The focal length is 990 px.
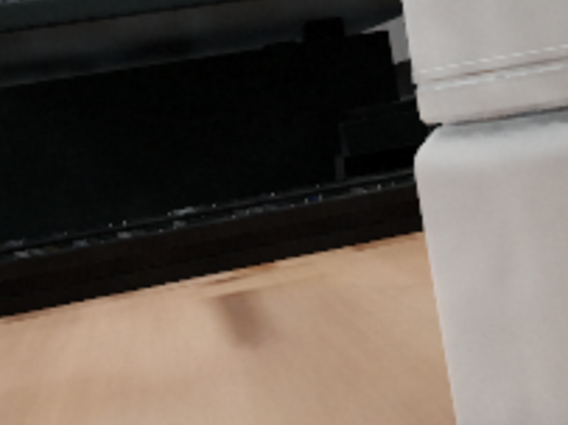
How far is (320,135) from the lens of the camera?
0.964 m

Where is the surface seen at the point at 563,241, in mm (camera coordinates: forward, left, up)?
(124, -36, -4)

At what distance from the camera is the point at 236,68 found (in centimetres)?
94.7

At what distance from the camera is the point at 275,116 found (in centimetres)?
95.6

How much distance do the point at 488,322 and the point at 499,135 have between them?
0.026 m

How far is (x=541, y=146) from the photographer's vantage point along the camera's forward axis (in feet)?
0.407

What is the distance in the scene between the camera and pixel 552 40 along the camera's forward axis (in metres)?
0.123

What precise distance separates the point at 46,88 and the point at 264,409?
771mm

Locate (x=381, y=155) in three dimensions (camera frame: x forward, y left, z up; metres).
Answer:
(0.901, -0.091, 0.052)

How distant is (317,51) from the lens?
3.144ft

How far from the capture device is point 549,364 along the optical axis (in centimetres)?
12.8

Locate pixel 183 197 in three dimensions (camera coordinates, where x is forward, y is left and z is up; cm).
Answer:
(94.7, 9.0, 1.3)

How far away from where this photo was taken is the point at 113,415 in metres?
0.210

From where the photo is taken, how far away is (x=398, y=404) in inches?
6.99
